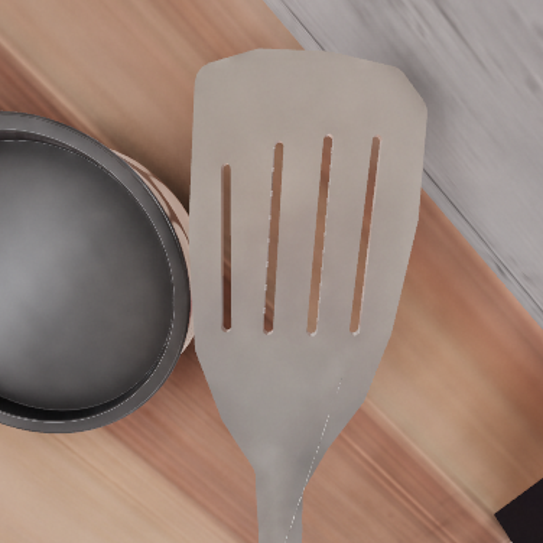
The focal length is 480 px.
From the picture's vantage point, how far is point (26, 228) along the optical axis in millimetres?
108

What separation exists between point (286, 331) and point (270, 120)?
1.23 inches

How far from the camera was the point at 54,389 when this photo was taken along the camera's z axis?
11.2cm

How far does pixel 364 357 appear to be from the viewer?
7.8 centimetres

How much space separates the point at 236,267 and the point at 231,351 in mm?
14

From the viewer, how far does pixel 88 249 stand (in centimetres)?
10.8

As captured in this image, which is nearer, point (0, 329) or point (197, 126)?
point (197, 126)

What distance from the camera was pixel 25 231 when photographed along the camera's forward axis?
0.108 metres

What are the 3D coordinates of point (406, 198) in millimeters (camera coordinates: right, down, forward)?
(21, -10, 77)

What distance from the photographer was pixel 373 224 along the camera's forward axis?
77 millimetres

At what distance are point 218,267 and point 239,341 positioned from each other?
12 mm

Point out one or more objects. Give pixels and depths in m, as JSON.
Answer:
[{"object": "turquoise handled slotted spatula", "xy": [303, 393], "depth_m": 0.079}]

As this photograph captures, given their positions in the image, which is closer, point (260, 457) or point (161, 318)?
point (260, 457)

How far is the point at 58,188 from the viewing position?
0.107 m

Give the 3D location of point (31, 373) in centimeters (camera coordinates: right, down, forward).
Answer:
(-5.6, 2.4, 11.2)

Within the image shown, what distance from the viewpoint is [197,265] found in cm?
7.9

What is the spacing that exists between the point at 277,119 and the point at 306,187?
1.0 centimetres
